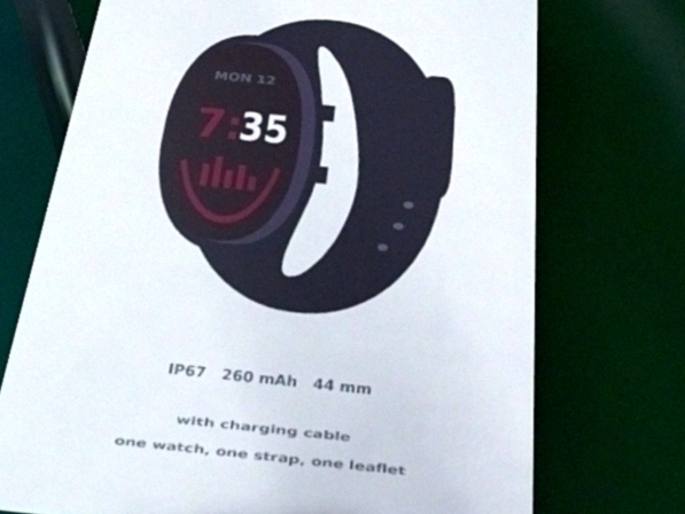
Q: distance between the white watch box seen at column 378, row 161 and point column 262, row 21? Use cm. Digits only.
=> 4.4
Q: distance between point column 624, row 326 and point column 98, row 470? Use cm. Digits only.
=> 13.9
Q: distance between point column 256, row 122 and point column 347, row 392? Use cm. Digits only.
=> 6.1
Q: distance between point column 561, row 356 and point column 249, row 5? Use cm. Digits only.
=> 11.9
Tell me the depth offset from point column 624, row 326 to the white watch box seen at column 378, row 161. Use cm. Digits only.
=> -3.9
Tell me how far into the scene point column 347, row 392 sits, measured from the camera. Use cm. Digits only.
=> 11.7
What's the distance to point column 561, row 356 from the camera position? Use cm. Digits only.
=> 17.5
